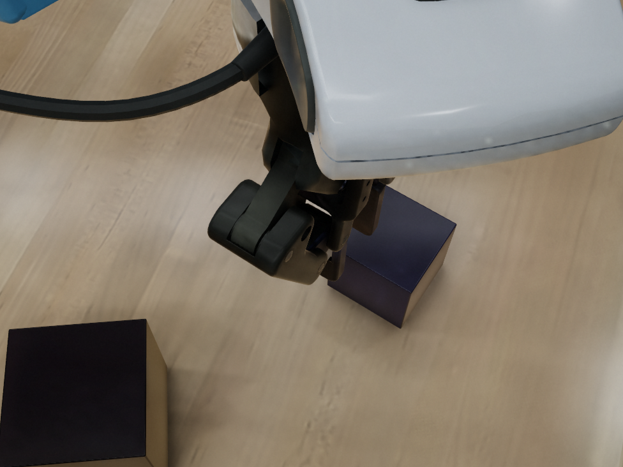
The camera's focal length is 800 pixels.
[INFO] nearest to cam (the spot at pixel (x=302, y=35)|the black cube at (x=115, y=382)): spot at pixel (x=302, y=35)
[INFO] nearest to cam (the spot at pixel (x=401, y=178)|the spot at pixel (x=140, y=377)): spot at pixel (x=140, y=377)
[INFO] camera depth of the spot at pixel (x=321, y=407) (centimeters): 43.4
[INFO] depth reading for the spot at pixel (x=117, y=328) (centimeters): 38.2
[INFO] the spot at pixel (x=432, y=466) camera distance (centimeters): 42.0
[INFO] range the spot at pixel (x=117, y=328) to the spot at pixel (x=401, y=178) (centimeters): 20.9
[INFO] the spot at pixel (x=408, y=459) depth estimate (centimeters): 42.1
